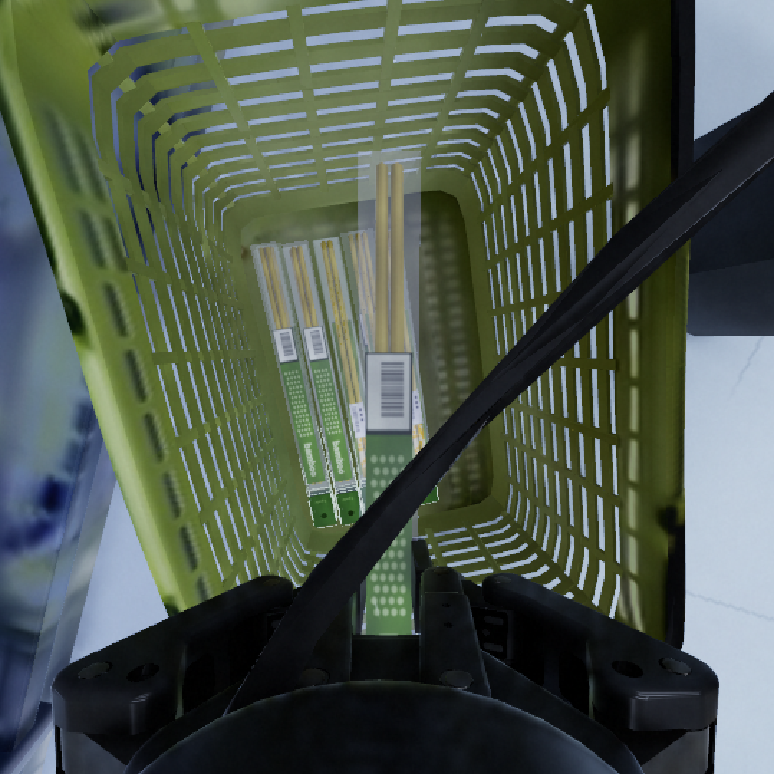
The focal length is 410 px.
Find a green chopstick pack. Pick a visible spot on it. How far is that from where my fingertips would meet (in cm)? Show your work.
Where the fingertips would meet: pixel (388, 563), depth ≈ 17.4 cm
Green chopstick pack: pixel (389, 368), depth ≈ 16.3 cm
Ahead = object depth - fingertip depth = 16.3 - 17.4 = -1.1 cm
Right of the fingertips ≈ 0.0 cm
Down from the fingertips ≈ -8.1 cm
Distance = √(ahead² + right² + down²) = √((-1.1)² + 0.0² + (-8.1)²) = 8.2 cm
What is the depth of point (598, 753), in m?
0.07
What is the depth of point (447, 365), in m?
0.44
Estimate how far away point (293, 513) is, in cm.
43.1
